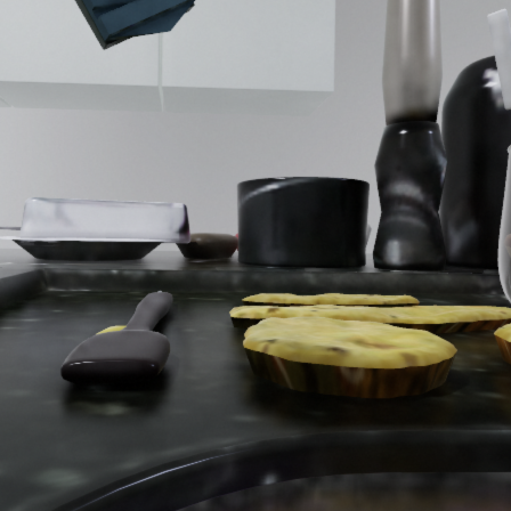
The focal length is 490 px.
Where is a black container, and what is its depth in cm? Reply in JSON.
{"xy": [305, 207], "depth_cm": 50.2}
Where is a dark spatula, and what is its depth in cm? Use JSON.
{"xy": [111, 347], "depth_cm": 17.4}
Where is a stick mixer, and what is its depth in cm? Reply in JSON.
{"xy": [418, 167], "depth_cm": 48.1}
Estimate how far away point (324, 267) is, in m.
0.51
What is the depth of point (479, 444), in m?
0.13
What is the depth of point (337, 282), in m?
0.46
